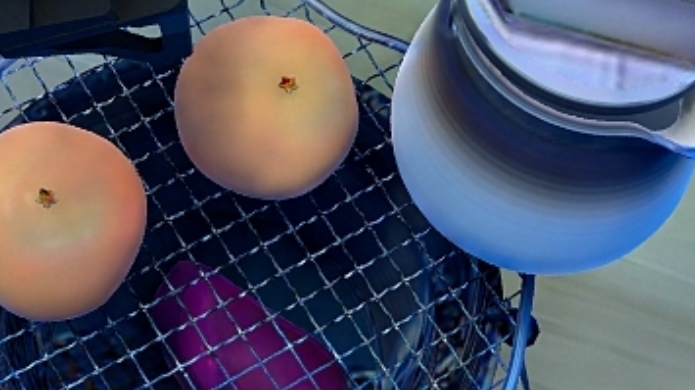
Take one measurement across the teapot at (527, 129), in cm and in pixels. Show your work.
Actual span ~ 11.6 cm
Edges: (391, 97), (694, 168)
Span in pixels = sqrt((694 - 391)**2 + (168 - 97)**2) = 311 px
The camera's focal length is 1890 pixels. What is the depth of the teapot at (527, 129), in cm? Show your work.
Distance from the camera = focal length * actual span / span in pixels = 1890 * 11.6 / 311 = 70.5 cm
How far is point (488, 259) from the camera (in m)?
0.709
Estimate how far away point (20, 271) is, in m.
0.703
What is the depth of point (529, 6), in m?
0.647
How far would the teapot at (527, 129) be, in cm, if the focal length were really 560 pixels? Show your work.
Distance from the camera = focal length * actual span / span in pixels = 560 * 11.6 / 311 = 20.9 cm
